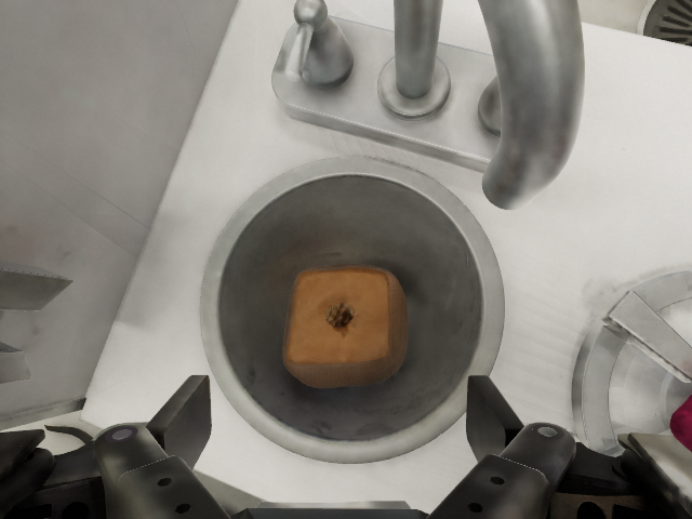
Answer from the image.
Query: hey which is further back, the tap knob at (329,52) or the tap spout at (528,100)
Use a full sentence.
Result: Seen from the camera, of the tap knob at (329,52) and the tap spout at (528,100) the further one is the tap knob.
Query: What is the depth value of the orange brown block at (325,328) in cm? Use a full sentence.
Result: The image puts the orange brown block at (325,328) at a depth of 25.8 centimetres.
Query: Find the distance between the surface at (539,150) and the camera. Use cm. Use a full sentence.
Result: From where the picture was taken, the surface at (539,150) is about 12.0 centimetres away.
Query: Which one's nearer, the surface at (569,506) or the surface at (422,503)? Use a full sentence.
Result: Between the surface at (569,506) and the surface at (422,503), the one that comes first in depth is the surface at (569,506).
